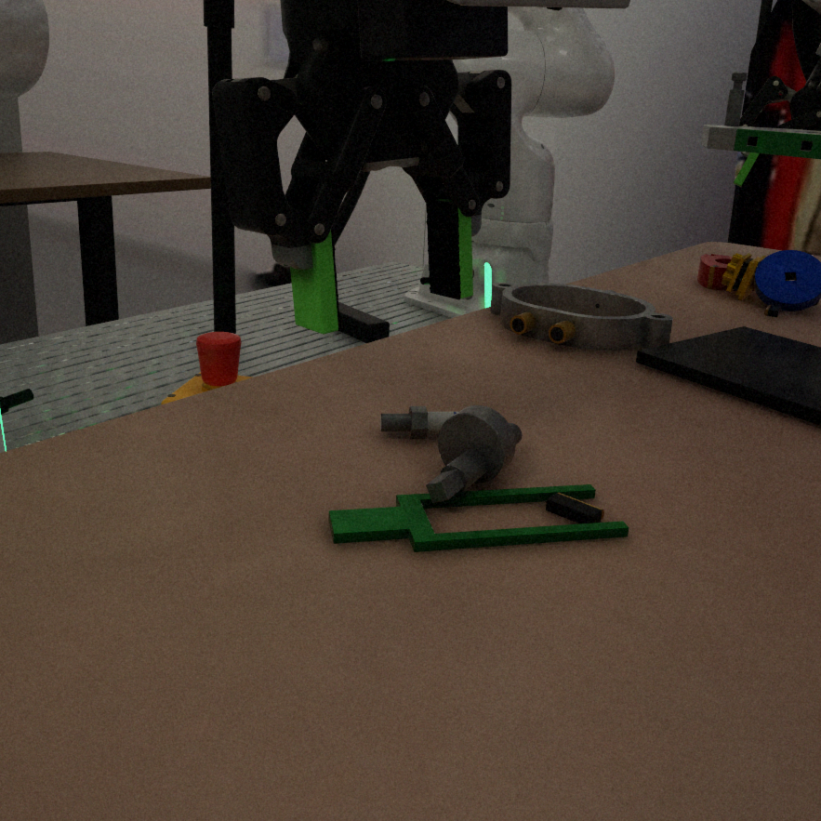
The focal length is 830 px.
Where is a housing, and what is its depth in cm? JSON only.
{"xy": [566, 324], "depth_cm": 62.8}
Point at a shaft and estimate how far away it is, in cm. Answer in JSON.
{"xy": [474, 449], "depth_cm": 40.0}
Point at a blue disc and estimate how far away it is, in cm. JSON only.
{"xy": [776, 271], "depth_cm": 80.5}
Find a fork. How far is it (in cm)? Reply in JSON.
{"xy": [351, 523], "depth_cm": 35.4}
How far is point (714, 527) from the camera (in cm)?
37.8
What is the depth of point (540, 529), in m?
0.357
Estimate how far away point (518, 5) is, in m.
0.258
